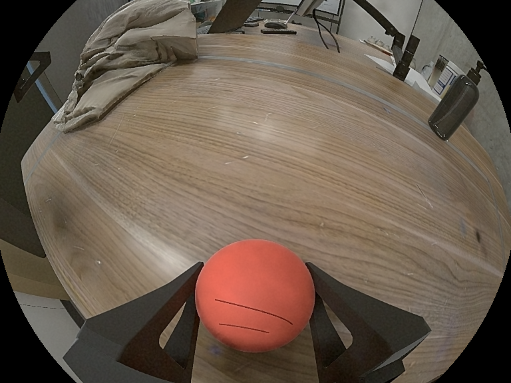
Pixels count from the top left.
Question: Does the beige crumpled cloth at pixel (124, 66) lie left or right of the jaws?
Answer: The beige crumpled cloth at pixel (124, 66) lies to the gripper's left.

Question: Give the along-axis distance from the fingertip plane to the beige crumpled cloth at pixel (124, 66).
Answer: The gripper's remaining advance to be level with the beige crumpled cloth at pixel (124, 66) is 23.5 centimeters.

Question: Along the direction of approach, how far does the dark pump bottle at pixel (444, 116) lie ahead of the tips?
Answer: For the fingertips to be even with the dark pump bottle at pixel (444, 116), the arm must advance 13.9 centimeters.

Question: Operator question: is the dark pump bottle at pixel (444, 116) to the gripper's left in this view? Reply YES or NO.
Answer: NO

